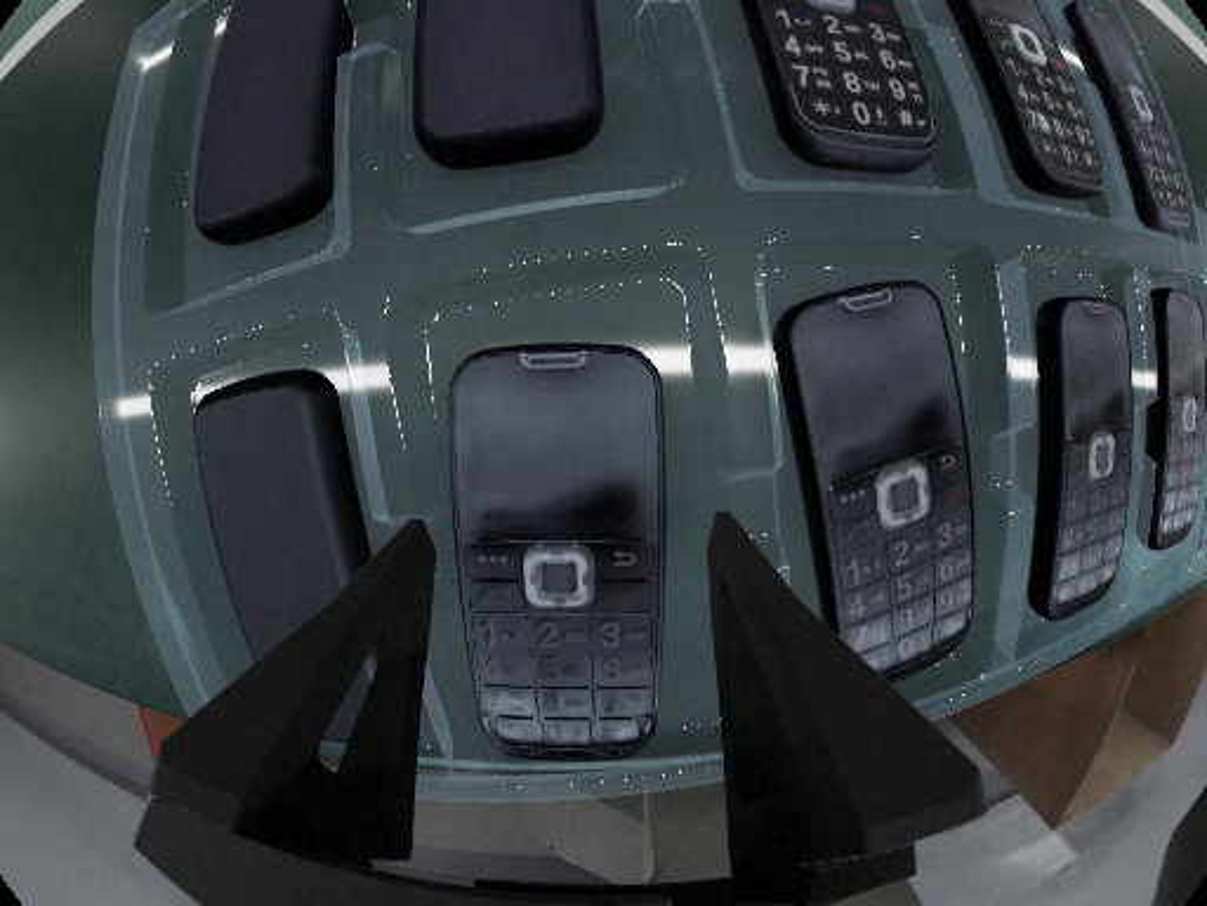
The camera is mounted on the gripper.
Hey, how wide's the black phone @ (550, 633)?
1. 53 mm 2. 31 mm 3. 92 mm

1

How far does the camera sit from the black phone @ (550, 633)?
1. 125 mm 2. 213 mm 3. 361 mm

1

